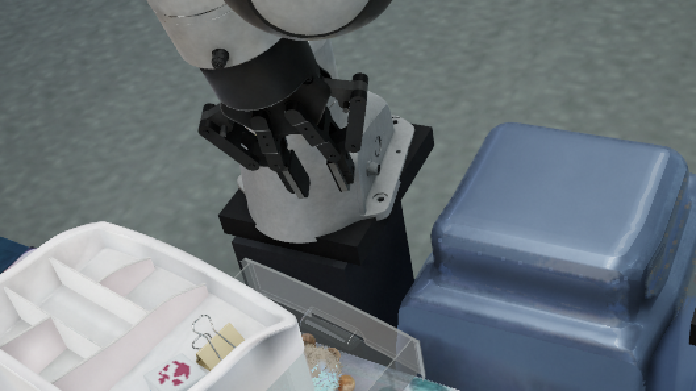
Q: Ranking point (632, 329) and the yellow binder clip @ (219, 342) by distance from the camera, which comes out farther? Use a full sentence.
A: Of point (632, 329) and the yellow binder clip @ (219, 342), the one farther from the camera is point (632, 329).
Q: Is the distance from the camera to point (304, 277) greater than the distance to point (230, 292)? (yes/no)
A: Yes
Q: What is the direct line distance between the yellow binder clip @ (219, 342) and point (304, 277)? Use a full sentence.
A: Measured point to point, the yellow binder clip @ (219, 342) and point (304, 277) are 37.6cm apart.
Q: Need to know the nearer one: point (321, 75) or point (654, 288). Use a full sentence.
A: Between point (321, 75) and point (654, 288), the one that comes first in depth is point (321, 75).
Q: Say whether point (596, 242) is located less than 200cm from the camera that shot this. (yes/no)
A: Yes
Q: depth from camera for point (516, 171)
Use a full sentence.
A: The distance from the camera to point (516, 171) comes out to 105.3cm.
